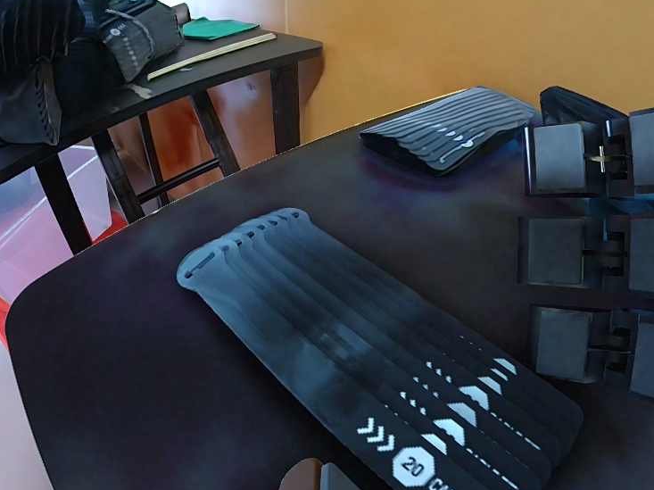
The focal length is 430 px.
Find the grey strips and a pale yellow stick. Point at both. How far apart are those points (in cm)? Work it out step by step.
Grey strips: pixel (313, 385), depth ~ 16.4 cm
Pale yellow stick: pixel (176, 67), depth ~ 46.9 cm
Offset in the image plane ~ 41.4 cm
Depth offset = 46.9 - 16.4 = 30.5 cm
Straight-line distance = sqrt(offset in the image plane**2 + depth offset**2) = sqrt(41.4**2 + 30.5**2) = 51.4 cm
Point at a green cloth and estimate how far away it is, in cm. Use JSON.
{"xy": [223, 29], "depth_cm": 61.6}
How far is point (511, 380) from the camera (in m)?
0.16
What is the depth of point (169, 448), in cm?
15.5
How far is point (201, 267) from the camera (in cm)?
22.4
